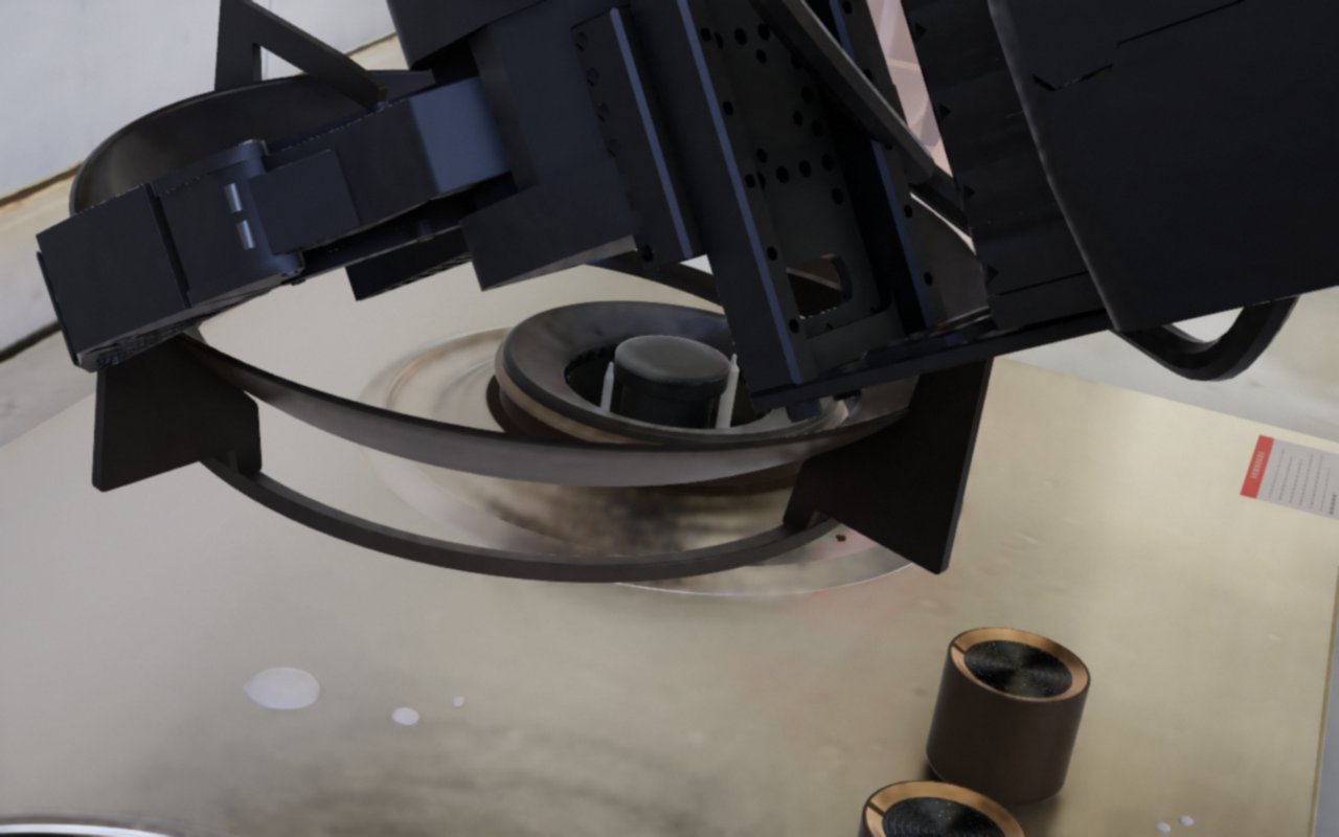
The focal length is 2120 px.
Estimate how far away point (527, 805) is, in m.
0.56
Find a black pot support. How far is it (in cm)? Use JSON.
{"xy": [883, 494], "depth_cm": 50.6}
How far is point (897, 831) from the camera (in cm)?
51.3
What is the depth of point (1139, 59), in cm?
22.0
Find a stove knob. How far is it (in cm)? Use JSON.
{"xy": [1025, 721], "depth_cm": 57.9}
